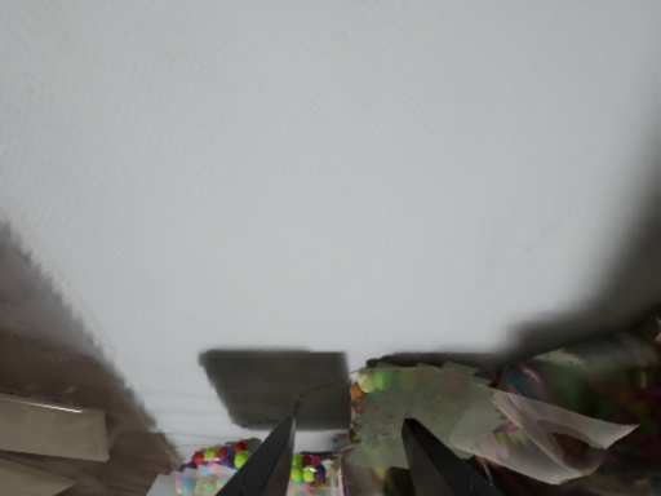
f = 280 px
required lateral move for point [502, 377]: Right.
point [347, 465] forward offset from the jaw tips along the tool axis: 0.02 m.
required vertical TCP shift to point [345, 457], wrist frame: Down by 0.05 m.
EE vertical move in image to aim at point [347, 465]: Down.
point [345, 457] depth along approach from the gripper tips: 0.03 m.
